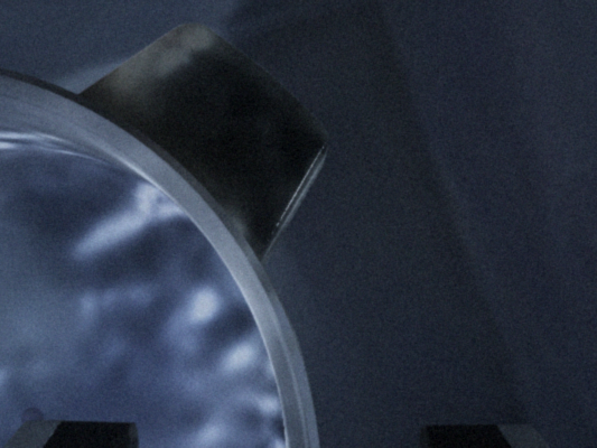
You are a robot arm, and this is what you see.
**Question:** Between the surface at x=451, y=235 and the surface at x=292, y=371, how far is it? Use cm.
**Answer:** 7.3 cm

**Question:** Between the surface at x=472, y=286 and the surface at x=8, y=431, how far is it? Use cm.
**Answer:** 10.8 cm

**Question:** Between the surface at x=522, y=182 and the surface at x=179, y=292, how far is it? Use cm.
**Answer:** 7.6 cm

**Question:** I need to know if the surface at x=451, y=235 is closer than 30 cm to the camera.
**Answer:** yes

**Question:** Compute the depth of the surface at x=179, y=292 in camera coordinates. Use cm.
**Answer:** 14.7 cm

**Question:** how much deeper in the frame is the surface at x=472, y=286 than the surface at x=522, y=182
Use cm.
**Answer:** 3.3 cm

